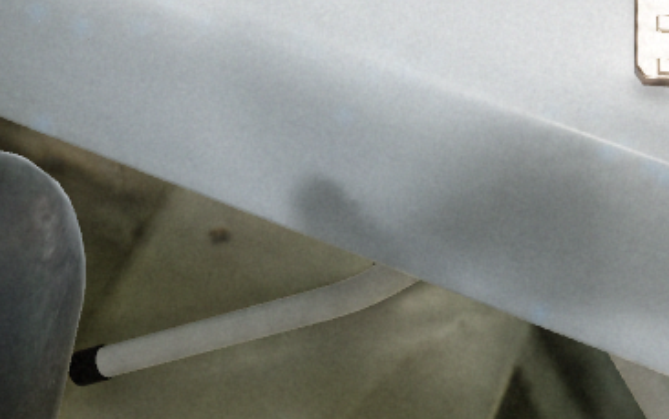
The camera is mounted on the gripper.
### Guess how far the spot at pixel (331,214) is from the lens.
As far as I can tell, the spot at pixel (331,214) is 16 cm from the camera.

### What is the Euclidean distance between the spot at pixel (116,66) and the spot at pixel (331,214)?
The spot at pixel (116,66) and the spot at pixel (331,214) sit about 3 cm from each other.

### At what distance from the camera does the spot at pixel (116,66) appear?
The spot at pixel (116,66) sits 16 cm from the camera.

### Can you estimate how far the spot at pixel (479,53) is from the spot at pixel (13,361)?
Between the spot at pixel (13,361) and the spot at pixel (479,53), the distance is 7 cm.

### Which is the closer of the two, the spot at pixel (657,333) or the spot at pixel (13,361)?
In the comparison between the spot at pixel (657,333) and the spot at pixel (13,361), the closer to the camera is the spot at pixel (13,361).

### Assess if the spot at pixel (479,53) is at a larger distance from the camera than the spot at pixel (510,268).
no

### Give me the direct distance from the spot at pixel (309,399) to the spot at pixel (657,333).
The spot at pixel (309,399) and the spot at pixel (657,333) sit about 76 cm from each other.

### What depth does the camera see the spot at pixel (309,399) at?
The depth of the spot at pixel (309,399) is 90 cm.

